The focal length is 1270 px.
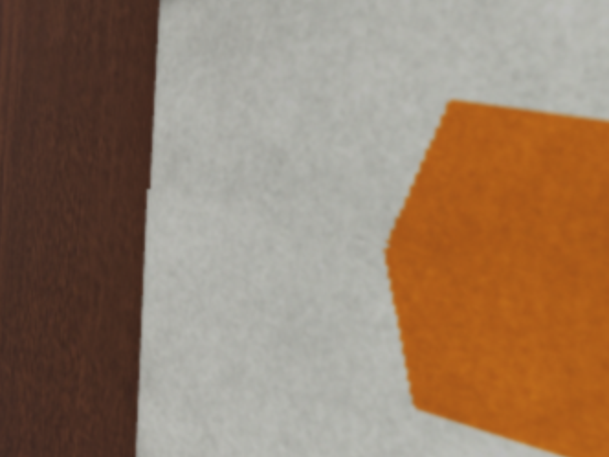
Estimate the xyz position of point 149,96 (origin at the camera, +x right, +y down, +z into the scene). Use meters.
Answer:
(-0.046, -0.039, 0.384)

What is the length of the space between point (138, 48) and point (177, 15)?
0.153ft

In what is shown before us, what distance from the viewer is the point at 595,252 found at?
242 mm

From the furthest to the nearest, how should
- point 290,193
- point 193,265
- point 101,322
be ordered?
1. point 101,322
2. point 193,265
3. point 290,193

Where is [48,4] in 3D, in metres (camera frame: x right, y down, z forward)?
(-0.083, -0.073, 0.426)

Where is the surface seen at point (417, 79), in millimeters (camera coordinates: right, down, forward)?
(24, -32, 276)

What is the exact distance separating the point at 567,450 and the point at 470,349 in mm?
31

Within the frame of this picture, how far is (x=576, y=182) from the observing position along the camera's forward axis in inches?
9.64

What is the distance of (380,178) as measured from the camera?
0.935 ft

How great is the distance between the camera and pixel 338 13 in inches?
11.59

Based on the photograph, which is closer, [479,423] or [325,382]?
[479,423]

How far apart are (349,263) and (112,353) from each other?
0.437 feet

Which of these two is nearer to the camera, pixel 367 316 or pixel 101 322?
pixel 367 316

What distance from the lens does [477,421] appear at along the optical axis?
265 millimetres

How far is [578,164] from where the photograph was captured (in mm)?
245

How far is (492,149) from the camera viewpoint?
261 millimetres

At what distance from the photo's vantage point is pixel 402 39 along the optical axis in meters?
0.280

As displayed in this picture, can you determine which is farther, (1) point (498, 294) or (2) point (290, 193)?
(2) point (290, 193)

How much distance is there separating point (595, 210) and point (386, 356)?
6.5 cm

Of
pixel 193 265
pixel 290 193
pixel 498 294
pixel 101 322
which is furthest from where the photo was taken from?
pixel 101 322

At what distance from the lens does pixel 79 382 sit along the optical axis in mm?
416

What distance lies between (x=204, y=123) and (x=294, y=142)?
0.037 metres

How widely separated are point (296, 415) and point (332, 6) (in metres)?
0.097
